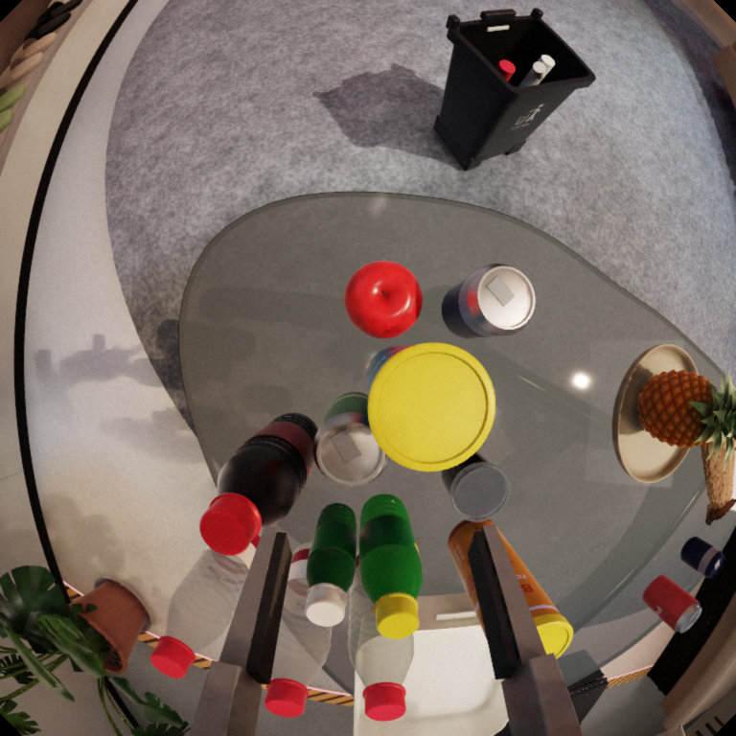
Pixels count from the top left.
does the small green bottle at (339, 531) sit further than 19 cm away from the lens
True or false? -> true
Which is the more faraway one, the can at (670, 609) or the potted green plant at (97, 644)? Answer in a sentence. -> Of the can at (670, 609) and the potted green plant at (97, 644), the one farther from the camera is the potted green plant.
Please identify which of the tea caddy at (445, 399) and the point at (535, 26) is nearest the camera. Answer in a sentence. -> Of the two, the tea caddy at (445, 399) and the point at (535, 26), the one nearest the camera is the tea caddy at (445, 399).
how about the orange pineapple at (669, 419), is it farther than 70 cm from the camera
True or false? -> false
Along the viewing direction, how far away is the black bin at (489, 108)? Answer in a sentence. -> From where the picture was taken, the black bin at (489, 108) is about 48.0 cm away.
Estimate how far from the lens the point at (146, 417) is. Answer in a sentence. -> From the lens, the point at (146, 417) is about 76.1 cm away.
